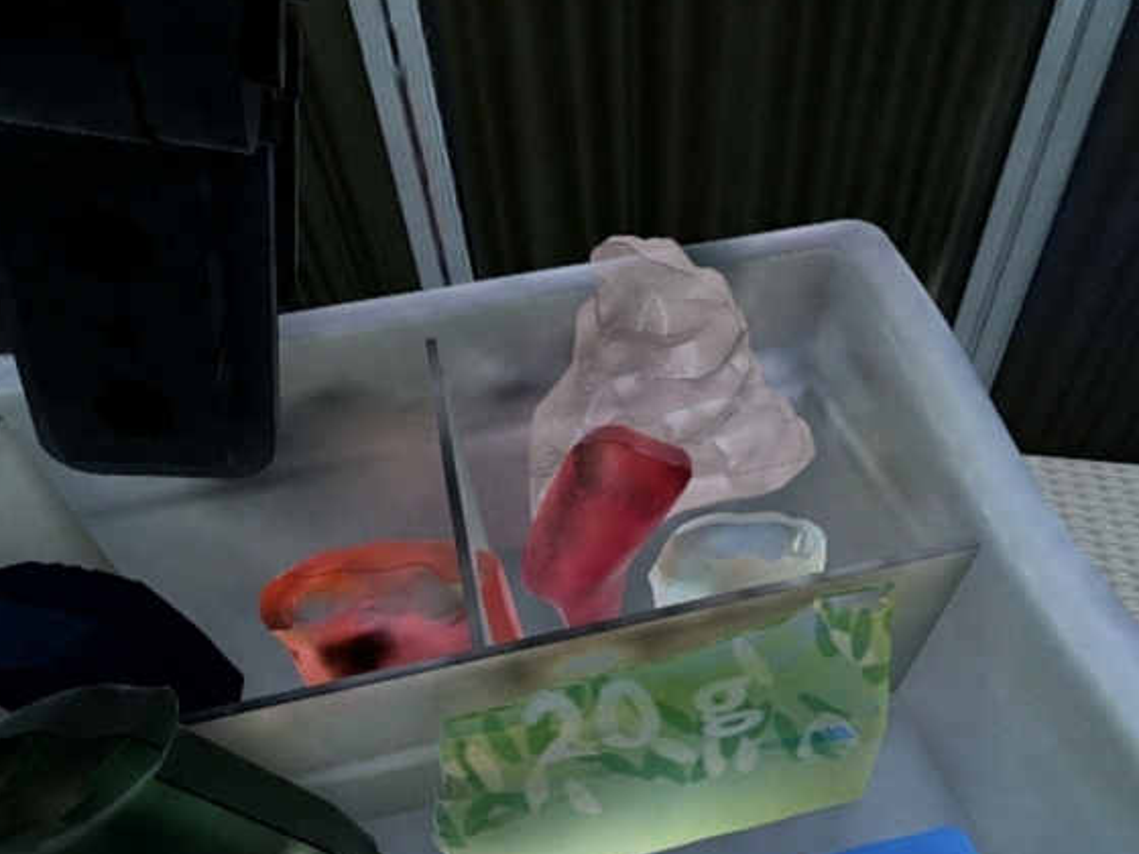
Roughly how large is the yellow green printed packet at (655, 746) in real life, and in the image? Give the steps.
Actual size ≈ 5.2 cm
Edges: (435, 807), (888, 682)
Size in pixels = √((888 - 435)² + (807 - 682)²) = 470 px
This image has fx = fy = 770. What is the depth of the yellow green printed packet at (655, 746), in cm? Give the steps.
Distance = focal length × actual size / size in pixels = 770 × 5.2 / 470 = 8.5 cm
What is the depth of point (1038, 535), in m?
0.087
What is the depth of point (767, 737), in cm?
8.8
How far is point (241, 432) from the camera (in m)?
0.081
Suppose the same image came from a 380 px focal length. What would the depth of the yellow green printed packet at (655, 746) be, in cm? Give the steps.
Distance = focal length × actual size / size in pixels = 380 × 5.2 / 470 = 4.2 cm
